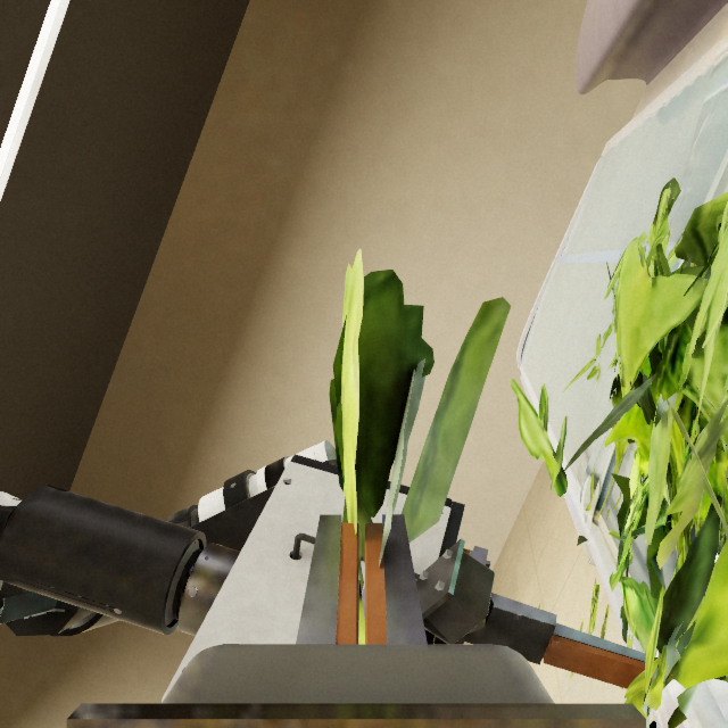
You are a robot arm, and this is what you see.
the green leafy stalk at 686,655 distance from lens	0.25 metres.
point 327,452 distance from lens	0.65 metres.
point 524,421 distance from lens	0.29 metres.
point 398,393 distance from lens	0.17 metres.
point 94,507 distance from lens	0.34 metres.
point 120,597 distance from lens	0.33 metres.
